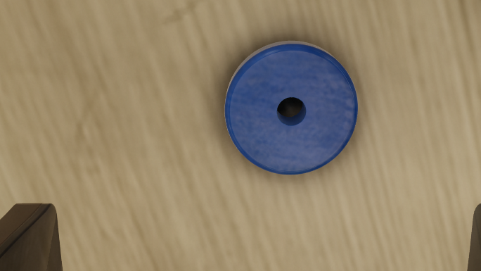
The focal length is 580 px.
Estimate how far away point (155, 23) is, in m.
0.164
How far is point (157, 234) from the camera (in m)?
0.183
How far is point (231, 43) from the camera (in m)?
0.166
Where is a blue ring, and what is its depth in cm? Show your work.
Position in the image: (333, 105)
Endpoints: (291, 41), (291, 175)
Apparent span = 175 − 41 = 134 px
Real span ≈ 3.8 cm
Depth = focal length × real span / apparent span = 580 × 3.8 / 134 = 16.4 cm
